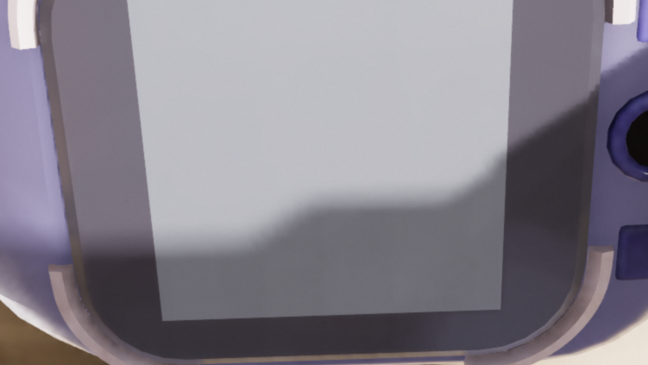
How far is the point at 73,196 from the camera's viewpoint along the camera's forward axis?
2.77 inches

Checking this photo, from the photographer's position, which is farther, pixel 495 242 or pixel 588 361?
pixel 588 361

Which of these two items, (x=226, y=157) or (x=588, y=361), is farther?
(x=588, y=361)

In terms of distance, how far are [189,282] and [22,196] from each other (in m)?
0.014

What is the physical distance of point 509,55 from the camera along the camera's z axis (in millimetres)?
67

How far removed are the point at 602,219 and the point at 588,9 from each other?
1.7 cm

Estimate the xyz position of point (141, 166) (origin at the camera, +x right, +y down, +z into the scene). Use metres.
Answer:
(-0.013, -0.001, 0.069)

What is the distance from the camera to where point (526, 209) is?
71mm

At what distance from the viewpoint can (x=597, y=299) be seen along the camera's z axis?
0.247ft

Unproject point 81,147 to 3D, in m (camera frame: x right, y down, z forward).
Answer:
(-0.017, -0.002, 0.069)

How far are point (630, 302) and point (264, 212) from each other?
0.030 m

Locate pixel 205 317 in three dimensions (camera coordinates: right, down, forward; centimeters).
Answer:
(-0.9, 1.0, 7.4)

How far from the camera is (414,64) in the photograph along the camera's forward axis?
0.067 meters

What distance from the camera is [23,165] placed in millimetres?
72

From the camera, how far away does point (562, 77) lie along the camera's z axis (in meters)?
0.067

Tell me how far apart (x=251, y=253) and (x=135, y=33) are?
0.73 inches

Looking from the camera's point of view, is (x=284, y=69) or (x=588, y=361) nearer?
(x=284, y=69)

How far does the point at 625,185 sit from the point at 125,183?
37 mm

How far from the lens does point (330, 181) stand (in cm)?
7.0

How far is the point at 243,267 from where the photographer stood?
73 mm

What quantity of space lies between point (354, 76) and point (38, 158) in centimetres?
2.4
